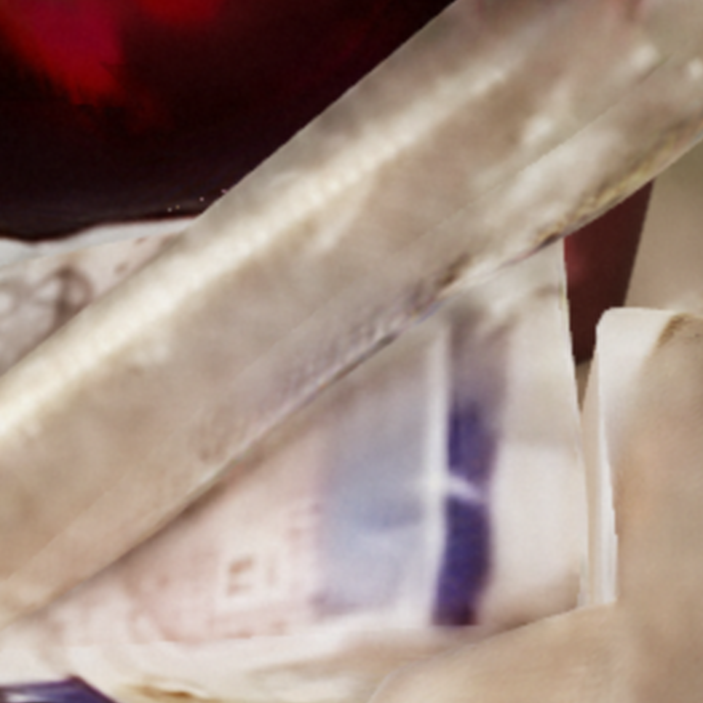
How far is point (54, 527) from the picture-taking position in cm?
40.0

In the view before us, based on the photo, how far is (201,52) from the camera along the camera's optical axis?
0.50m

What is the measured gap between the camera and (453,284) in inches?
15.45

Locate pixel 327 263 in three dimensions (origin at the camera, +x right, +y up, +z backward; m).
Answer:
(-0.008, 0.028, -0.385)

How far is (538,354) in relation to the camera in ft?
1.37

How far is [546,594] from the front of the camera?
0.36m

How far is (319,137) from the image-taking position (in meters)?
0.41

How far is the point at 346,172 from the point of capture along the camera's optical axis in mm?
394

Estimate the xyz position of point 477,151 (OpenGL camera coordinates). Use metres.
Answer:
(0.040, 0.062, -0.380)

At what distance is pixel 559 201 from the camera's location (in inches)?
14.95

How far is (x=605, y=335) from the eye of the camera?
457 millimetres
